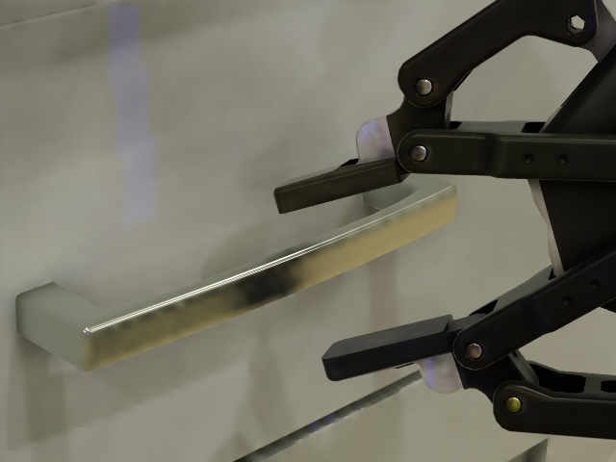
What's the depth of the spot at <498, 17> in this frame? In inches, please. Just the number. Answer: 17.3
What distance separates the spot at <180, 198> from the camera? In inches, please. Just the number. Answer: 18.7
Roughly how far is the spot at <498, 17> from the spot at <544, 166> in the actual scene? In inches, please. Just the number. Answer: 1.6
Distance between the spot at <419, 276> and the spot at <31, 86> please
In inches, please. Just the number. Answer: 7.7
